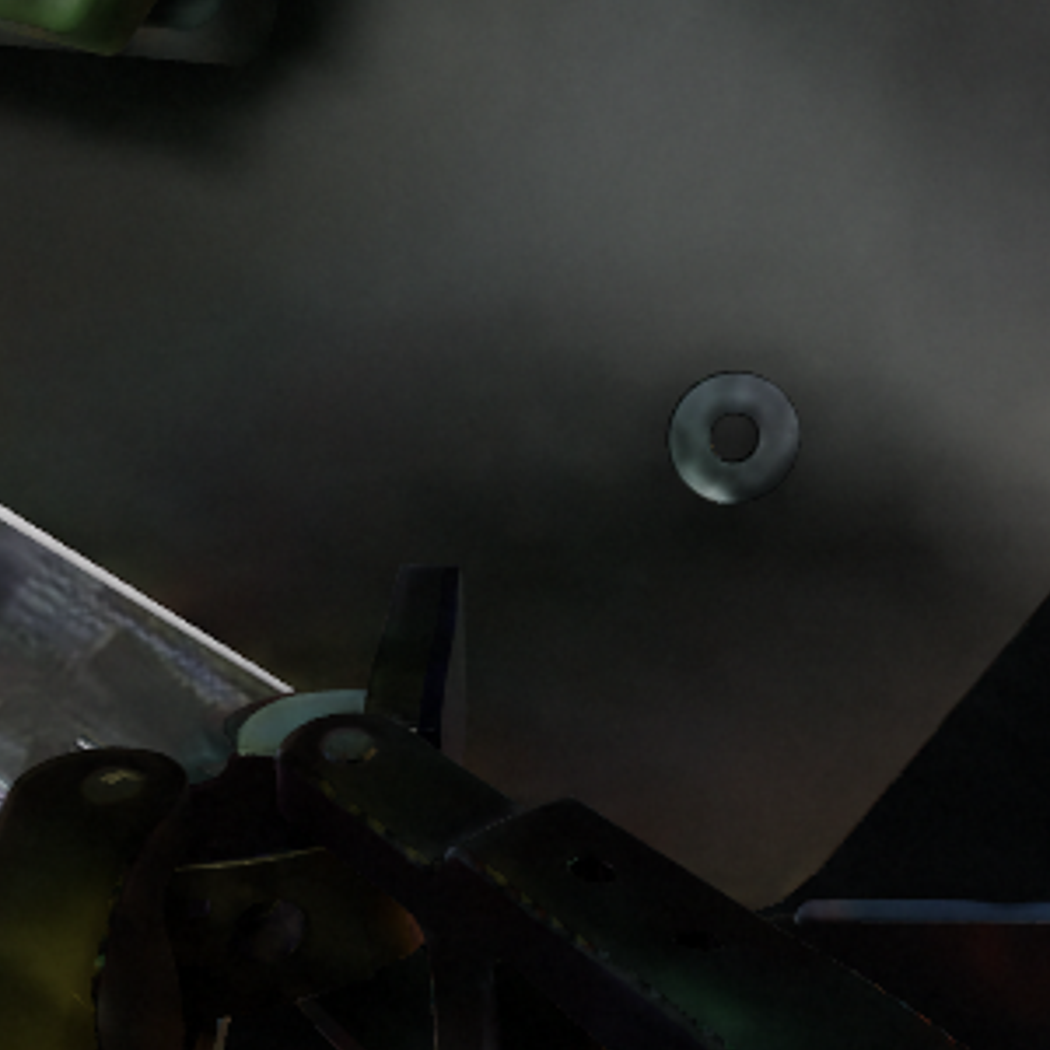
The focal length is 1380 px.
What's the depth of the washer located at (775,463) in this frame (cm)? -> About 19.8cm from the camera.
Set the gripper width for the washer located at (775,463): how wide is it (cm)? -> It measures about 1.9cm.
